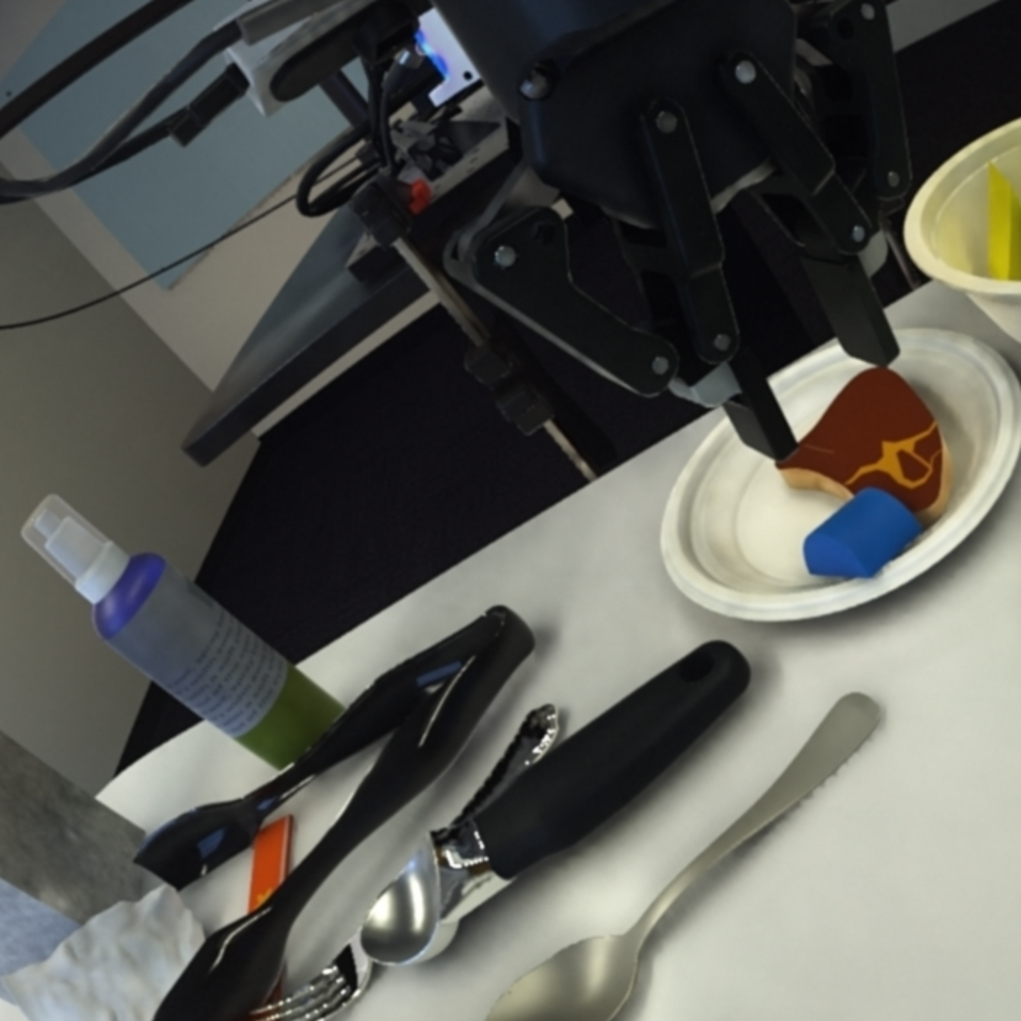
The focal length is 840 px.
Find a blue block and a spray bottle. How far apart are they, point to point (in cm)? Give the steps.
Blue block: pixel (876, 540), depth ≈ 27.6 cm
Spray bottle: pixel (277, 732), depth ≈ 38.9 cm
Offset across the image ≈ 27.7 cm
Depth offset = 38.9 - 27.6 = 11.3 cm
Distance = √(offset across the image² + depth offset²) = √(27.7² + 11.3²) = 29.9 cm
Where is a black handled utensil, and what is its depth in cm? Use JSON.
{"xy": [429, 893], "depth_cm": 29.9}
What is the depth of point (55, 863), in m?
0.383
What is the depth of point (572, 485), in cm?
197.1
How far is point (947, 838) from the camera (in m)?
0.215
